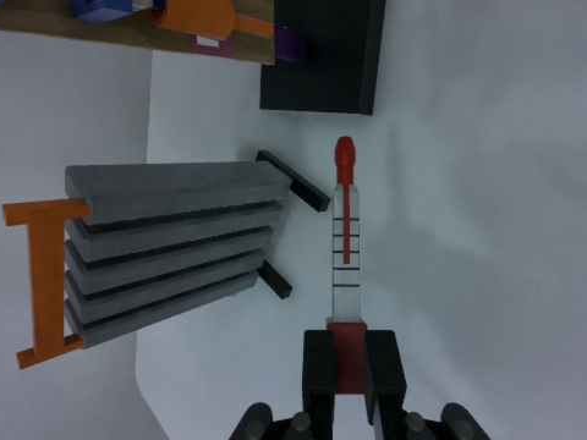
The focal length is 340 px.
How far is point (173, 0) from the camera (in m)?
0.106
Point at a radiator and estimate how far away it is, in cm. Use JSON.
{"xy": [208, 229], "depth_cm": 19.0}
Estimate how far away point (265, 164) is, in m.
0.225
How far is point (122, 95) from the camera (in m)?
0.353
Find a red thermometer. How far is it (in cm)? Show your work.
Position in the image: (352, 350)
Endpoints: (346, 135), (346, 394)
Apparent size = 394 − 135 = 259 px
Real size ≈ 7.7 cm
Depth = focal length × real size ÷ apparent size = 340 × 7.7 ÷ 259 = 10.1 cm
